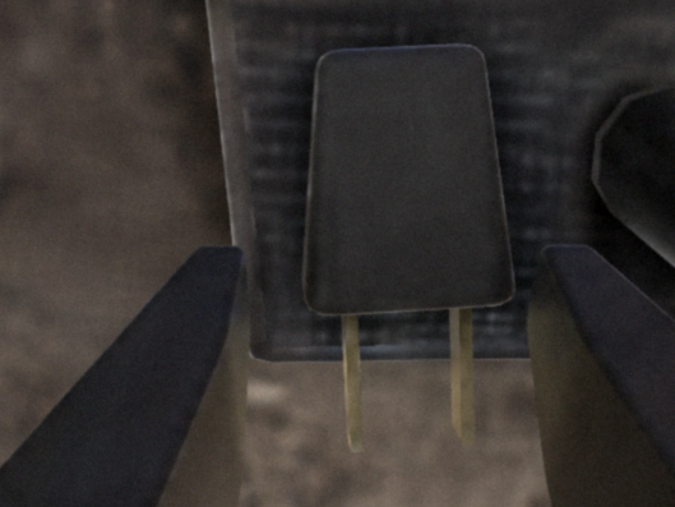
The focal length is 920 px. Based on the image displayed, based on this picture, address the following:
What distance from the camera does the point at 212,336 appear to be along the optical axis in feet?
0.219

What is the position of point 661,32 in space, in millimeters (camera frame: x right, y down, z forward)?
(35, -24, 100)

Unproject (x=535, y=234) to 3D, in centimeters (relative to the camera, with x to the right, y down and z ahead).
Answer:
(2.3, -0.2, 10.6)

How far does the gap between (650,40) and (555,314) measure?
0.041 meters

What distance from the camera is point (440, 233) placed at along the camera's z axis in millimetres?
90

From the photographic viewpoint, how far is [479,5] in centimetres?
9.8

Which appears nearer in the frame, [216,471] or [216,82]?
[216,471]

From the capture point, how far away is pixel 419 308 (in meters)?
0.091

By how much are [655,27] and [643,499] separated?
0.059 meters

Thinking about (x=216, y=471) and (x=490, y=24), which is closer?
(x=216, y=471)

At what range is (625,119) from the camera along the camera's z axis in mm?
97

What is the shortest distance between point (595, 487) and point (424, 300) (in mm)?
28

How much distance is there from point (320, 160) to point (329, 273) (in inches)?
0.44

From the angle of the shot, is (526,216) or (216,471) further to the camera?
(526,216)

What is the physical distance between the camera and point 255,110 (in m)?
0.099

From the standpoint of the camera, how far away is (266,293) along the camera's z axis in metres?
0.106

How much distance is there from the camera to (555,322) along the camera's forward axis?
75 mm

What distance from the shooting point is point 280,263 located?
0.105 meters

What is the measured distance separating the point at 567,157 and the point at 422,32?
0.022 meters

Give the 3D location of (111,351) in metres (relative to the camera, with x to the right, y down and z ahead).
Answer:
(-0.016, 0.007, 0.065)
